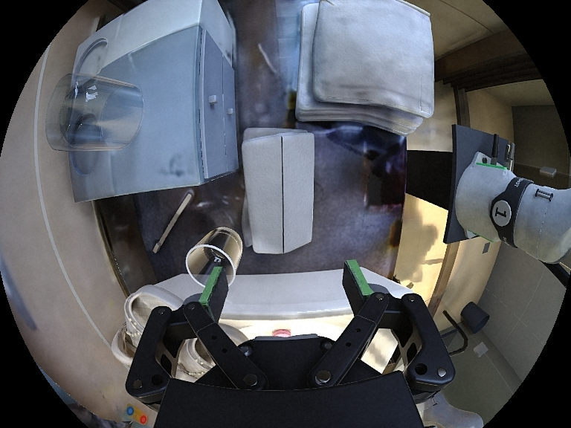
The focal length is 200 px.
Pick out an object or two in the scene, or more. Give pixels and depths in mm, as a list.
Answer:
- towel [360, 66]: 178 mm
- clear glass cup [92, 97]: 80 mm
- toothbrush [159, 244]: 328 mm

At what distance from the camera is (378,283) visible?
0.26 metres

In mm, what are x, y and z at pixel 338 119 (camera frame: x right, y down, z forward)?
(77, -137, 261)

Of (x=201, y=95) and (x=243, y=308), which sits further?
(x=243, y=308)

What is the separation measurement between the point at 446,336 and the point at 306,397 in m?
0.76

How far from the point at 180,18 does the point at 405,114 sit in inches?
11.77

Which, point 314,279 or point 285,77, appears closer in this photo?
point 285,77

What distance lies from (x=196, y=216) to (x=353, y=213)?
266mm

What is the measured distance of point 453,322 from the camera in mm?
616

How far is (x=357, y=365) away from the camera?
6.2cm

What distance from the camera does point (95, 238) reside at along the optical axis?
0.23 m

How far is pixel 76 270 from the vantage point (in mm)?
173

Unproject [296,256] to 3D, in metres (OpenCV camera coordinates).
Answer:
(0.019, 0.074, 0.343)

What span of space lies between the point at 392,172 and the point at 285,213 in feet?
0.64

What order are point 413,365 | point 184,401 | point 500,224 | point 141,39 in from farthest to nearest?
point 500,224 > point 141,39 > point 413,365 > point 184,401

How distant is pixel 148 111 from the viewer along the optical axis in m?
0.14

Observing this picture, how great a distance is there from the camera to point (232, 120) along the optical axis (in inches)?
9.88

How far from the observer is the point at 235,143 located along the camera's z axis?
0.885 ft
